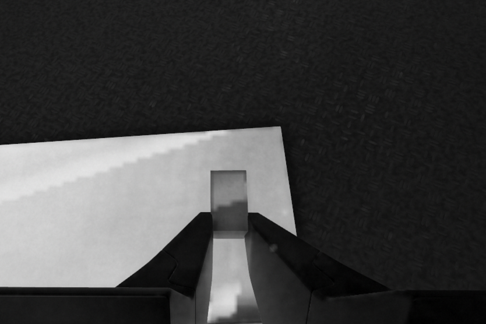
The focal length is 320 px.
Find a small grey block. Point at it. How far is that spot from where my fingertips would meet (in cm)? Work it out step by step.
Where the fingertips would meet: pixel (225, 227), depth ~ 11.0 cm
Small grey block: pixel (230, 191), depth ~ 10.6 cm
Forward = object depth - fingertip depth = 10.6 - 11.0 = -0.4 cm
Right of the fingertips ~ 0.2 cm
Down from the fingertips ~ -1.2 cm
Straight-line distance = sqrt(forward**2 + right**2 + down**2) = sqrt((-0.4)**2 + 0.2**2 + (-1.2)**2) = 1.3 cm
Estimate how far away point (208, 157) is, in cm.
19.4
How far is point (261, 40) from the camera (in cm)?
22.9
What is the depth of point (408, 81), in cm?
21.0
